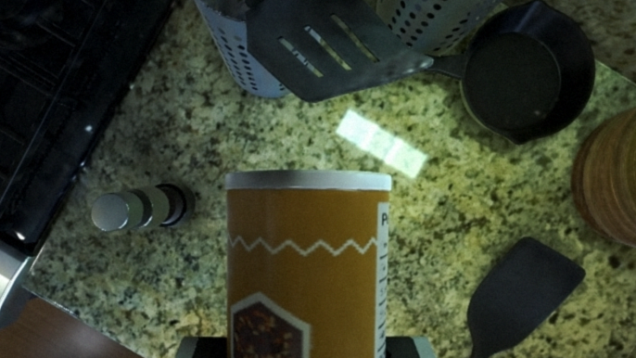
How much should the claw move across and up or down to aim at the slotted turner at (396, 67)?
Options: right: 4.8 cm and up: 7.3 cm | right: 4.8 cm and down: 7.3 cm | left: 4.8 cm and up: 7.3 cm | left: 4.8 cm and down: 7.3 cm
right: 4.8 cm and up: 7.3 cm

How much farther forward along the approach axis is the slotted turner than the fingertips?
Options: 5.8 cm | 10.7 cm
10.7 cm

